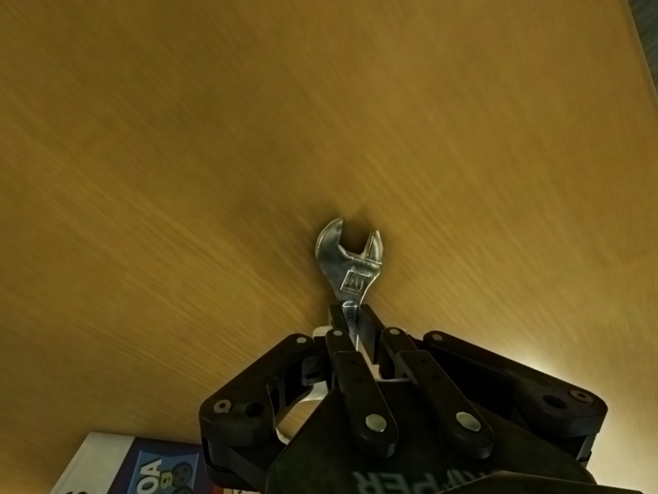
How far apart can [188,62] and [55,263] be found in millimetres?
144

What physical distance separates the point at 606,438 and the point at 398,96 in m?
0.406

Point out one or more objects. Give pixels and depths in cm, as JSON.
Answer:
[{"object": "silver adjustable wrench", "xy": [339, 258], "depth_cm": 15.1}]

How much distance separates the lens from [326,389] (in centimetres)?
18.9

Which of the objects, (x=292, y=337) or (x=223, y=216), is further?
(x=223, y=216)

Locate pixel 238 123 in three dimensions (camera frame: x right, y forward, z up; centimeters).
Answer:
(-4.9, 13.0, 6.0)

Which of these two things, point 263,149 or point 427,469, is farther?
point 263,149

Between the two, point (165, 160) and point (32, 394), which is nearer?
point (165, 160)

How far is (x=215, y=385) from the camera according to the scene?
0.627 ft

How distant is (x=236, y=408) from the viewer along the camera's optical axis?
71 mm

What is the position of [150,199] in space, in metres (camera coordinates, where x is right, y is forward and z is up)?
(-0.104, 0.135, 0.025)

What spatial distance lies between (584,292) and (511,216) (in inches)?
3.65

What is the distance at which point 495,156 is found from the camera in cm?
15.7

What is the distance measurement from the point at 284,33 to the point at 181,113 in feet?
0.197

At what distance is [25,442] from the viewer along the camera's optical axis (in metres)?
0.187

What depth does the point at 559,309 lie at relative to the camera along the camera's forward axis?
206 millimetres

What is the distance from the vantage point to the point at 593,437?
0.279ft

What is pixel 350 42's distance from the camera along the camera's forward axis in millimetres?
127
